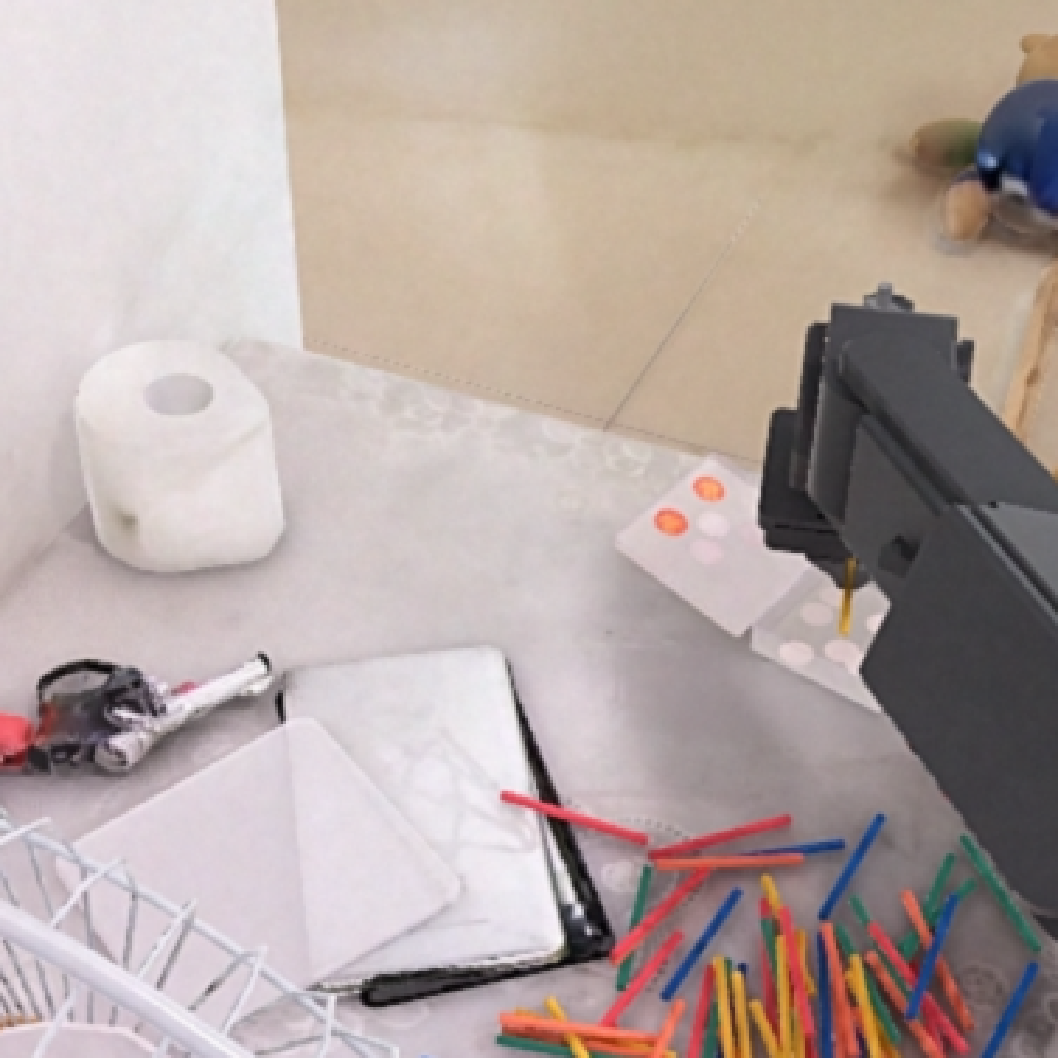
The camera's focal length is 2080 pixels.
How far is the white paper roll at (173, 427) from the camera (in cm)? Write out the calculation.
Actual span ≈ 12.7 cm
Edges: (161, 340), (193, 569)
Span in the image = √((193 - 161)² + (569 - 340)²) = 231 px
Depth = focal length · actual span / span in the image = 2080 · 12.7 / 231 = 114.4 cm
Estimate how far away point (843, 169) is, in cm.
237.8
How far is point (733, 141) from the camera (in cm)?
241.6
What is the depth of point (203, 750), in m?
1.050
